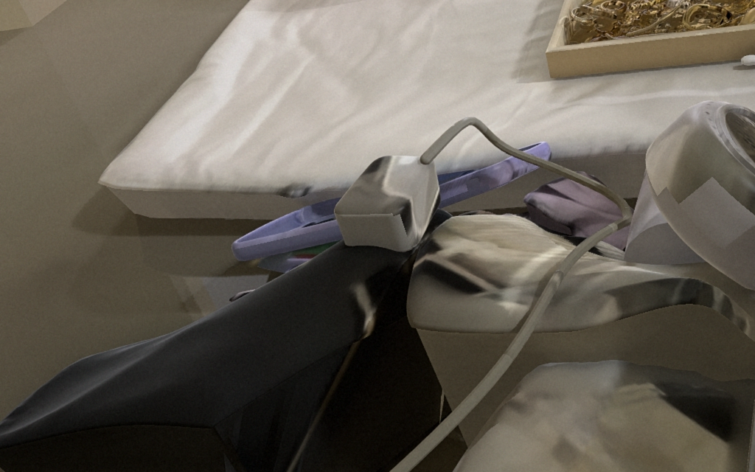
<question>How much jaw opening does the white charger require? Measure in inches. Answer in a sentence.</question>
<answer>The white charger has a width of 1.5 inches.</answer>
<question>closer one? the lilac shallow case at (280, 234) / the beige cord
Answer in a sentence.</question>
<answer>Between the lilac shallow case at (280, 234) and the beige cord, the one that comes first in depth is the beige cord.</answer>
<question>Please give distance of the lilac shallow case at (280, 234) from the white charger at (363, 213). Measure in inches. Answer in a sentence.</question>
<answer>The Euclidean distance from the lilac shallow case at (280, 234) to the white charger at (363, 213) measures 4.0 inches.</answer>
